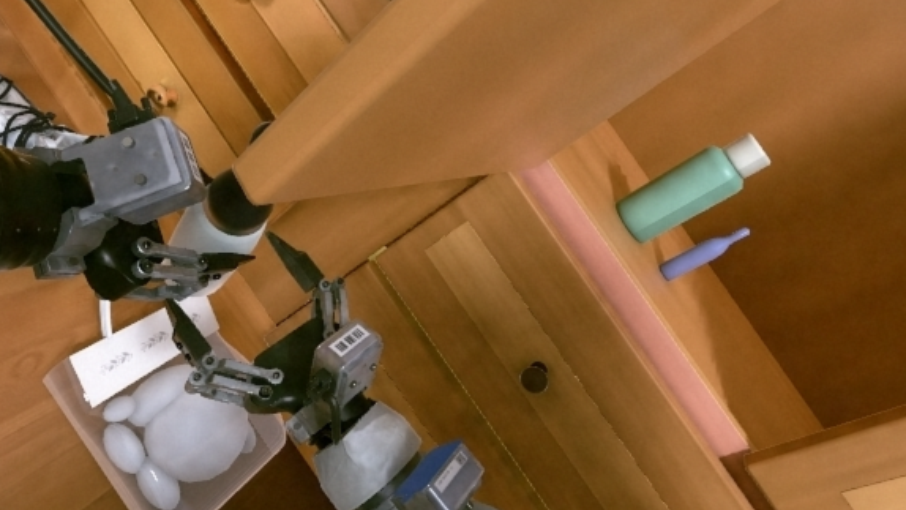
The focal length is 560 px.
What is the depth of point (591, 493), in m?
0.603
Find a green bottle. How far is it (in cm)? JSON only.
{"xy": [696, 180], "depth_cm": 64.2}
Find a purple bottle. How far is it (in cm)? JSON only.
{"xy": [703, 250], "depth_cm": 67.7}
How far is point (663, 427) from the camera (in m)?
0.550
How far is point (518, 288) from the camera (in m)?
0.572
